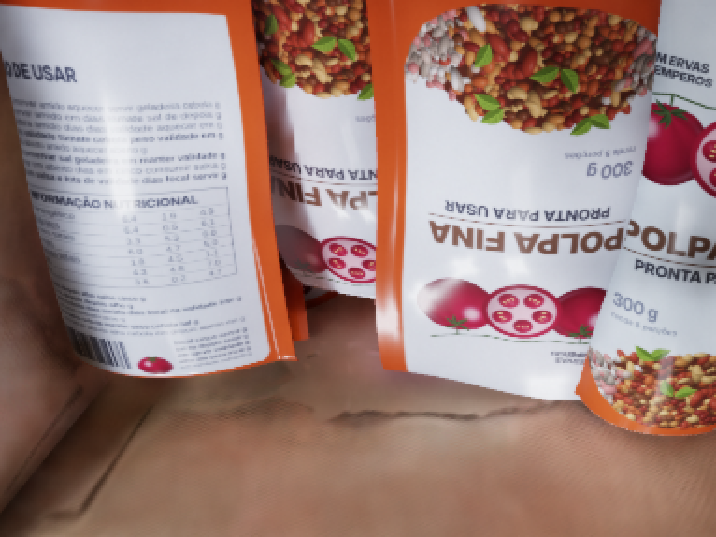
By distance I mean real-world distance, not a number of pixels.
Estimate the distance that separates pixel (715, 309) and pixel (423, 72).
13.0cm.
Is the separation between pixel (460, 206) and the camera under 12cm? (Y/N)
N.
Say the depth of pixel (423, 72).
22.1cm.
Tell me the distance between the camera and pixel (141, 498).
29.8cm.
